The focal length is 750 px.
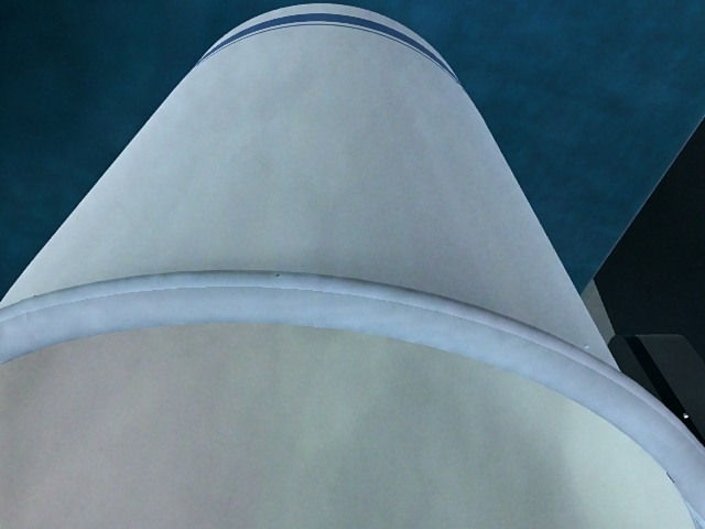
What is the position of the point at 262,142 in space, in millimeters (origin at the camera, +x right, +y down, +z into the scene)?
(-8, -10, 64)

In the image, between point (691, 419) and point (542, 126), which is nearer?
point (691, 419)

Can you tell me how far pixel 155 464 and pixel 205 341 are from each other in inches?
0.99

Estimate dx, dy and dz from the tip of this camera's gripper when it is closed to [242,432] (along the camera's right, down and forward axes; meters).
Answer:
(-0.012, 0.010, 0.025)

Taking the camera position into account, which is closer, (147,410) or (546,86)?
(147,410)

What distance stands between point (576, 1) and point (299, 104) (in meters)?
0.162

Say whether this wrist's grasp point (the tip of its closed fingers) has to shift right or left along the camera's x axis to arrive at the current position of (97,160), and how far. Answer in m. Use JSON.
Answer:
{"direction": "left", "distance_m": 0.077}

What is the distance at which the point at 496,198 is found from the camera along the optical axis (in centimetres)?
6.9

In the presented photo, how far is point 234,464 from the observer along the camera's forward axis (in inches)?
4.29

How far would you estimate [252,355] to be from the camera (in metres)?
0.126

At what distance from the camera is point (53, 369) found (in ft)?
0.287

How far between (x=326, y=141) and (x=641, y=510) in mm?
45

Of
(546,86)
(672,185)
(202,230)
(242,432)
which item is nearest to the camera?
(202,230)

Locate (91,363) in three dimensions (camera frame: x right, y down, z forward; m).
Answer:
(-0.034, 0.013, 0.097)

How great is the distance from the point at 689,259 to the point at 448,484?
309 millimetres

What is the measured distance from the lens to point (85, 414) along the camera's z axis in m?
0.094

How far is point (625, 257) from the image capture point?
423mm

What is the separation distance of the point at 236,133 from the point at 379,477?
62mm

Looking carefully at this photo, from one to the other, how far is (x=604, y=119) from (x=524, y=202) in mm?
165

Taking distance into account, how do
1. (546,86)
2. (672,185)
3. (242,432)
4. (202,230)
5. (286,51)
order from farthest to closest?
(672,185), (546,86), (242,432), (286,51), (202,230)

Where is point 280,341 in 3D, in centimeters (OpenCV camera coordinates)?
(-1.3, 1.3, 13.0)

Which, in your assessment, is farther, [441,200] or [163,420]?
[163,420]

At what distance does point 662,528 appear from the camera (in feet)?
0.214

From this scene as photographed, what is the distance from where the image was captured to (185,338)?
118 millimetres

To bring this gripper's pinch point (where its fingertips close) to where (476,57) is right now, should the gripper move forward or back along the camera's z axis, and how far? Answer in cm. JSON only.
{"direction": "forward", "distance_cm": 13.0}

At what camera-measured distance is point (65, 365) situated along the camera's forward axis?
9.1 cm

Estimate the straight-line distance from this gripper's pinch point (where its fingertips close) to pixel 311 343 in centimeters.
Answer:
4.3
